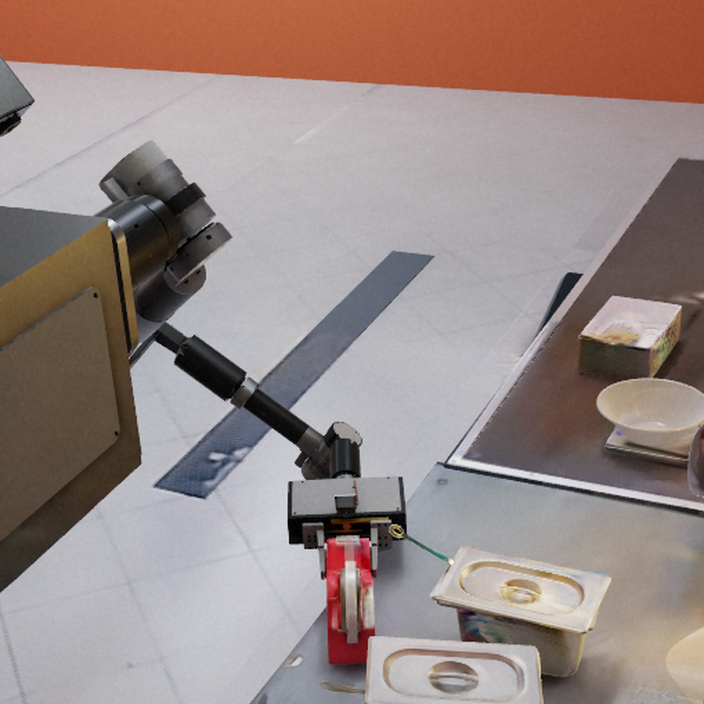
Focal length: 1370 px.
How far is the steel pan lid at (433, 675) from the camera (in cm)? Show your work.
True size ≈ 17.9 cm
Edge pixels: (366, 671), (540, 682)
Size in pixels = sqrt((540 - 366)^2 + (682 - 671)^2) = 174 px
Depth = focal length * true size / size in pixels = 1370 * 17.9 / 174 = 140.9 cm
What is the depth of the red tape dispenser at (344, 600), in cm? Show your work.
True size ≈ 5.5 cm
Edge pixels: (326, 600), (373, 600)
Size in pixels = 373 - 326 = 47 px
Depth = focal length * true size / size in pixels = 1370 * 5.5 / 47 = 160.3 cm
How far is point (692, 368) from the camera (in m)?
2.196
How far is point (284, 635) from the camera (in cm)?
296.3
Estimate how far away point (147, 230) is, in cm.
150.4
